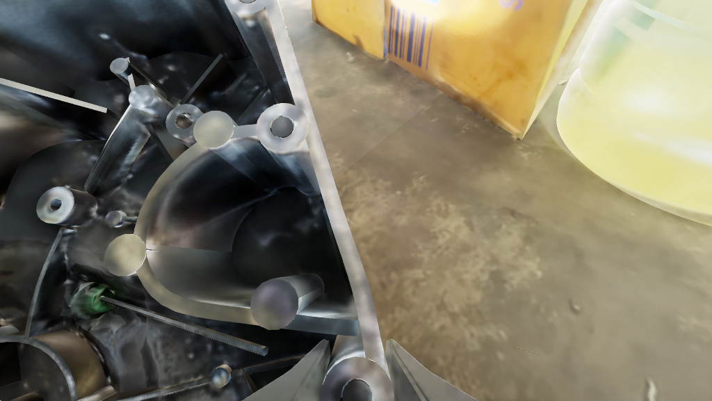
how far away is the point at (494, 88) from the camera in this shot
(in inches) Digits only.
16.7
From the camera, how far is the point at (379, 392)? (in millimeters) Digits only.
87
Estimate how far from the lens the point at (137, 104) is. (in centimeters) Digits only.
14.7
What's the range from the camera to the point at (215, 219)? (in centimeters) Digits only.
14.0
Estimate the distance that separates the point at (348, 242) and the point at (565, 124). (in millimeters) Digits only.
444
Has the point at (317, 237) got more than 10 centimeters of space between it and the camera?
yes
